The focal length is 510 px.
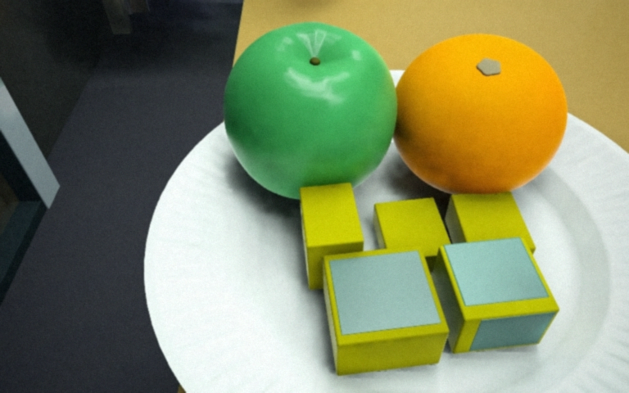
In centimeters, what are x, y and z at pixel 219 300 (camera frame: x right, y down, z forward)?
(-3.7, 4.1, 20.0)

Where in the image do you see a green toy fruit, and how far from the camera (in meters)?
[323, 89], 0.193 meters

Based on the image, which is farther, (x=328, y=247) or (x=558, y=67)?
(x=558, y=67)

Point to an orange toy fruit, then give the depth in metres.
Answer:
(453, 119), 0.206 metres

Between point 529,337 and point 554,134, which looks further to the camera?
point 554,134

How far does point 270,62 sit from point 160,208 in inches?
3.21

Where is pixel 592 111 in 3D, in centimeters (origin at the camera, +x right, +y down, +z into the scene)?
(16.0, -4.9, 29.3)

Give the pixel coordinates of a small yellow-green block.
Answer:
[323, 219]

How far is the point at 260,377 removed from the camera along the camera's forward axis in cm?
17.7

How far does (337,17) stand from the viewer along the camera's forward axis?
37.8cm

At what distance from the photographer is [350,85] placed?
19.6 cm

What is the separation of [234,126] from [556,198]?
153 mm

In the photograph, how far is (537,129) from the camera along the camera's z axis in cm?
20.4

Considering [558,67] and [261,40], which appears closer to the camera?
[261,40]

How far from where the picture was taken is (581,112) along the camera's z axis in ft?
0.961

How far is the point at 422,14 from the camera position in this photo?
1.241 feet

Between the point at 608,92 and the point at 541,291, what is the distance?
185mm

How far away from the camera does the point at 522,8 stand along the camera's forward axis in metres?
0.380

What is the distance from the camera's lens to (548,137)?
20.8cm

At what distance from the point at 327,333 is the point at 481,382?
0.194 ft
